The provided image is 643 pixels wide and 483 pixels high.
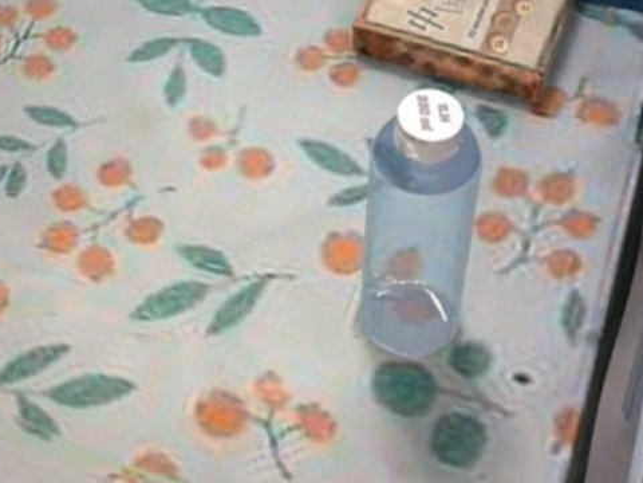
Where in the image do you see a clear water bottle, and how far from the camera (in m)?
(419, 209), 0.907 m

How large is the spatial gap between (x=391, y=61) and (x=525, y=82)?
80 mm

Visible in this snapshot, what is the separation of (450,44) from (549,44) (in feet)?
0.18

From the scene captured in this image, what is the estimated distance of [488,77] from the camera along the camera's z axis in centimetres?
111.4

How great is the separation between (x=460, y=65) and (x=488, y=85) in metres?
0.02

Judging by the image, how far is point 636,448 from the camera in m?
1.71

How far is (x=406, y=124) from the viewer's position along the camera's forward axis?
0.89 metres

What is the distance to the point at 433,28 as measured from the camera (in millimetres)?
1118

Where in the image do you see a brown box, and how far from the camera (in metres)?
(444,15), 1.124 metres

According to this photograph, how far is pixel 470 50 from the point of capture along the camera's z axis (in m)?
1.11

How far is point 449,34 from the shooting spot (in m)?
1.12

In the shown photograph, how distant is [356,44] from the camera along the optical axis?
113.0 cm

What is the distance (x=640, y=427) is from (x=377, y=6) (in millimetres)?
712

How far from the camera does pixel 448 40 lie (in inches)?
43.81

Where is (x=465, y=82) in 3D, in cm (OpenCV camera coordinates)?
(8.3, -9.1, 112.4)

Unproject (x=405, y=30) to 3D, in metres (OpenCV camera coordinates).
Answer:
(0.048, -0.120, 1.117)
